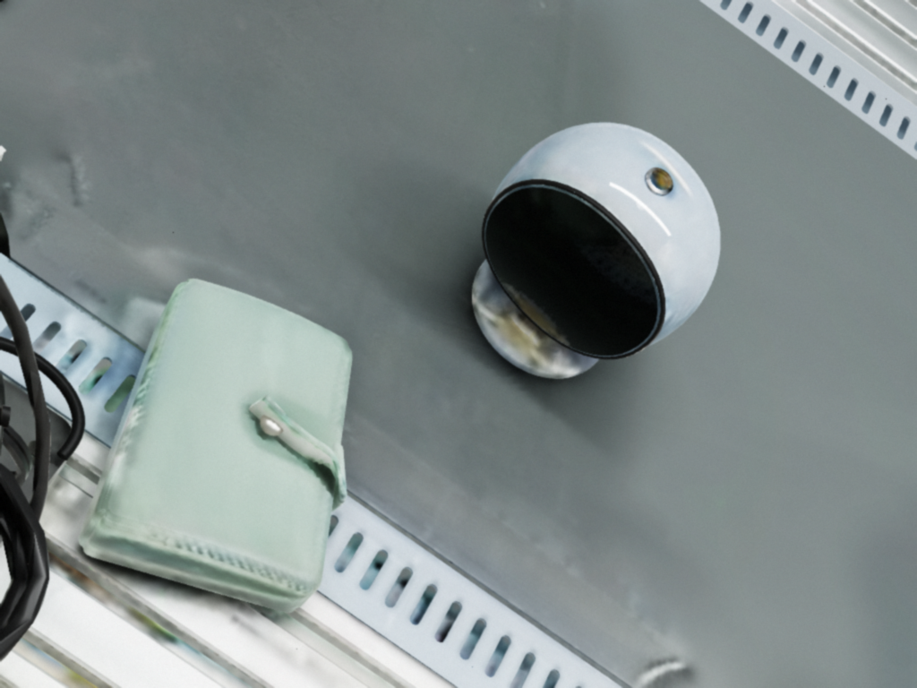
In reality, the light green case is 0.078 metres wide.
